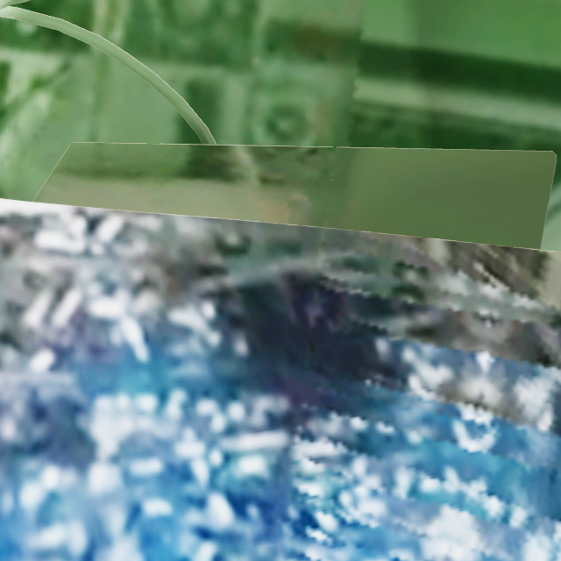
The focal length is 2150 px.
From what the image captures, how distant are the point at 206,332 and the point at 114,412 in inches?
1.11

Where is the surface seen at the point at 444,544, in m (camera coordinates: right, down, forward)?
(0.036, 0.058, 0.468)

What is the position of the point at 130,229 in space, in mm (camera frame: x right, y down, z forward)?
(-34, -11, 479)

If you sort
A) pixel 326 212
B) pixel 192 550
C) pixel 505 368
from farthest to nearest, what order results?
pixel 326 212 → pixel 505 368 → pixel 192 550

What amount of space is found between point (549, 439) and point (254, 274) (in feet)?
0.249

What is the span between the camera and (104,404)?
18.23 inches

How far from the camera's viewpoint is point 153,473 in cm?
46.0

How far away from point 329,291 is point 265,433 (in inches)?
1.47

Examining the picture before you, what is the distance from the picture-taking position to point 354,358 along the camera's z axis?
0.479 metres

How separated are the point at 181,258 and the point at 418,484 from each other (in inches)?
2.86

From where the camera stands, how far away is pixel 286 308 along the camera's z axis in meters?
0.480

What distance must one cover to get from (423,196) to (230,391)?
0.312 feet

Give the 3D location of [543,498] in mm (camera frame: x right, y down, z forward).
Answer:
(58, 48, 477)

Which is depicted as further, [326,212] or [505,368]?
[326,212]

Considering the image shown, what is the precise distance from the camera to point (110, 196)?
0.552 metres

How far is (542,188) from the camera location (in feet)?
1.767

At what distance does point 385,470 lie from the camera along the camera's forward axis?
0.471m

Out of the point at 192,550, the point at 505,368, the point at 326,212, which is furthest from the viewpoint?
the point at 326,212

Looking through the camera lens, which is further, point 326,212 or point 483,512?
point 326,212

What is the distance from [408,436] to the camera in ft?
1.559

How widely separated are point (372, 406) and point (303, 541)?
3.5 centimetres

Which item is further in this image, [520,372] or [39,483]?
[520,372]

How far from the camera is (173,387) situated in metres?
0.468
